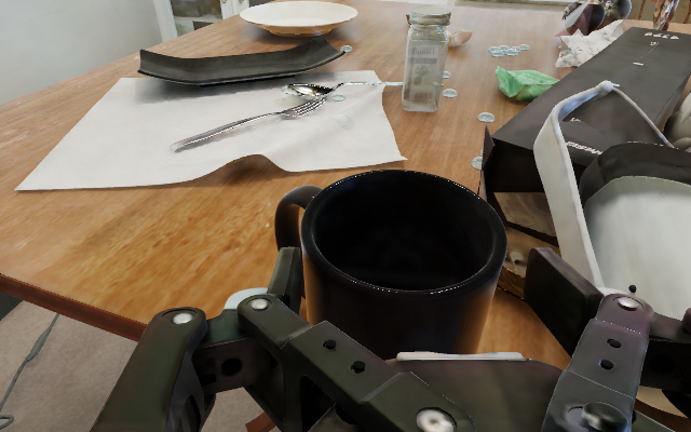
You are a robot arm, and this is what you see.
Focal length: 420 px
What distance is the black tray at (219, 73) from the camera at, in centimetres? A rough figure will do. 56 cm
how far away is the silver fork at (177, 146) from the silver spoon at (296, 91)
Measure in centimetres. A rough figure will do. 17 cm
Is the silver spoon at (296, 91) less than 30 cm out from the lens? No
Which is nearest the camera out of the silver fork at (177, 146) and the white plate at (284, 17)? The silver fork
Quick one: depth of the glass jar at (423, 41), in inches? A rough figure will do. 17 in
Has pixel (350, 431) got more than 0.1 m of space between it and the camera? No
